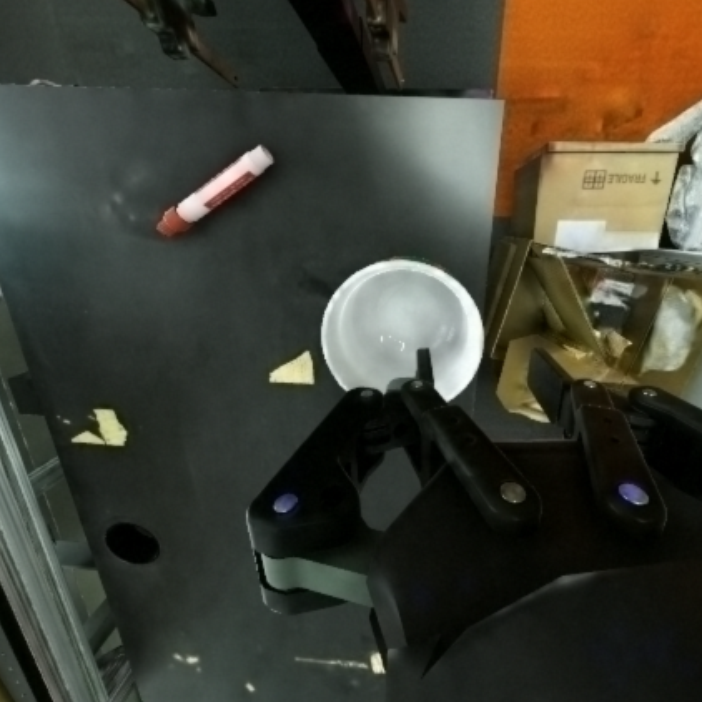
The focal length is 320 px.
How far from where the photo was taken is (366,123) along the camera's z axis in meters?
0.259

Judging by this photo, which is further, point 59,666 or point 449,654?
point 59,666

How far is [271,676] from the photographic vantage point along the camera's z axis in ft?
1.949

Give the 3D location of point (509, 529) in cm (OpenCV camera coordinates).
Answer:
(3.4, 3.4, 6.0)

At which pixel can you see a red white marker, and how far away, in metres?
(195, 212), 0.314 metres

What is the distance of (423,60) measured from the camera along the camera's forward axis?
0.781 meters

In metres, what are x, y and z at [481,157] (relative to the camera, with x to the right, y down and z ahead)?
(0.122, -0.170, 0.242)

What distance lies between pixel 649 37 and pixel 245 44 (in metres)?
1.092

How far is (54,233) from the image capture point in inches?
14.96

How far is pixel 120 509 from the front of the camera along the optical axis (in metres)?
0.516

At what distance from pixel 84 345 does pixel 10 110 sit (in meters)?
0.220

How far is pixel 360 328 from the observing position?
0.313 meters

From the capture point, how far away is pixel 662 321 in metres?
0.574

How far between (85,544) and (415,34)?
158.3 cm

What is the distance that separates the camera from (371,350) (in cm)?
31.6

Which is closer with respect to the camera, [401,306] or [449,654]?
[449,654]

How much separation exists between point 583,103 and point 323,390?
104.9 centimetres

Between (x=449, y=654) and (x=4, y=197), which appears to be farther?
(x=4, y=197)
